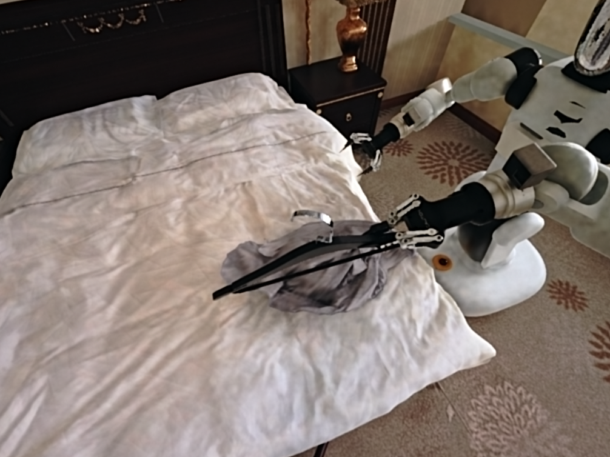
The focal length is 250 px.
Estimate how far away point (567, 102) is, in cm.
60.2
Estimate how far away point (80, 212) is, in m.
1.182
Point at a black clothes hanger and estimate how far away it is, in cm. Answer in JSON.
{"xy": [331, 245], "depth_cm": 38.2}
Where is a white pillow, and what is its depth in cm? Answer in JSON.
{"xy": [71, 139], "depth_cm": 150.2}
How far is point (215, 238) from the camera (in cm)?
107.2
